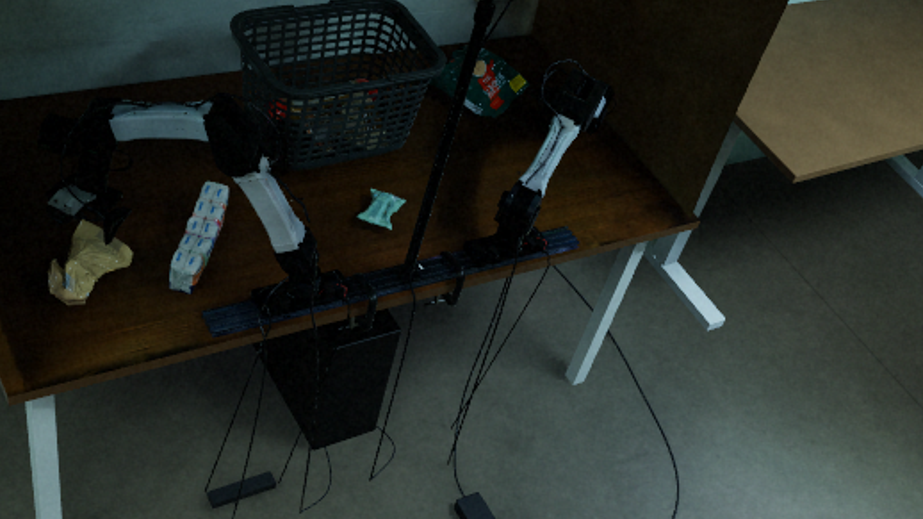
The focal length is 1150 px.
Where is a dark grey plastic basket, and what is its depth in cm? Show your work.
Pixel: (303, 147)
Edge pixels: (330, 0), (359, 158)
Apparent size = √((359 − 330)² + (158 − 0)²) = 161 px
Physical size ≈ 36.7 cm
Distance from the camera = focal length × physical size ÷ apparent size = 1150 × 36.7 ÷ 161 = 262.1 cm
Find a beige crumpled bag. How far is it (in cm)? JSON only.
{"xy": [81, 275], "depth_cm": 224.6}
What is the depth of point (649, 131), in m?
2.973
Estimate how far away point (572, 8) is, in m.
3.099
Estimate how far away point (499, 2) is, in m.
3.153
